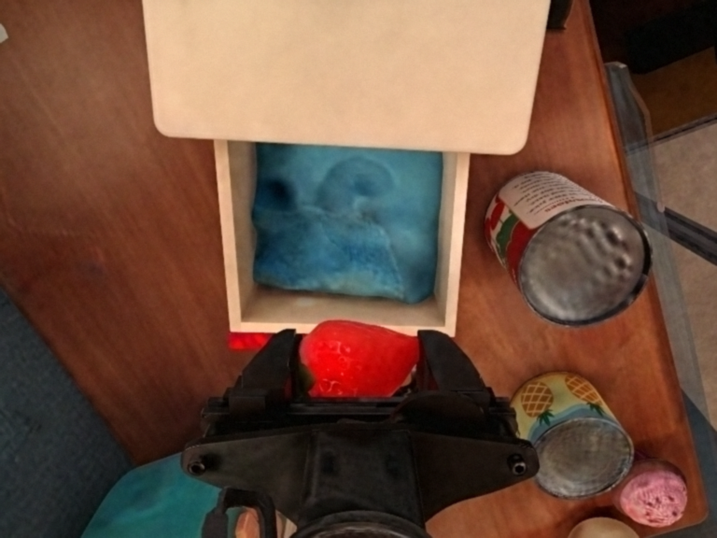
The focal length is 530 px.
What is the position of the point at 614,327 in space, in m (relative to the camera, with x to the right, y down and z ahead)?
(0.172, 0.039, 0.353)

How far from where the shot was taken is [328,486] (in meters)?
0.125

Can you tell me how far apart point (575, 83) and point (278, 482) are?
0.263 m

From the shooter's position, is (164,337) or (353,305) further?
(164,337)

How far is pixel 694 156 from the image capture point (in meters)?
0.963

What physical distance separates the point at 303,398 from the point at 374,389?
0.027 m

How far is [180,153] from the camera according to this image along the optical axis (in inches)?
12.28

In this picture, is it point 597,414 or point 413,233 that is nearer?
point 413,233

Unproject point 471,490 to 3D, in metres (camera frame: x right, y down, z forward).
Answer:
(0.033, 0.064, 0.153)

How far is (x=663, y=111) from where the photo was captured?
2.546 ft

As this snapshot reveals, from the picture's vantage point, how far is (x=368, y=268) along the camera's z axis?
26.3cm

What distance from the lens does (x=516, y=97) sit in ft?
0.665

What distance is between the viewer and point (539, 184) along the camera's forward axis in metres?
0.287

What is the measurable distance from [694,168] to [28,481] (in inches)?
43.07

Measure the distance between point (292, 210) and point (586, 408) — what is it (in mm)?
217

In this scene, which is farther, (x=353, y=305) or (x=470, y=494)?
(x=353, y=305)

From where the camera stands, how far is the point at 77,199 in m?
0.323
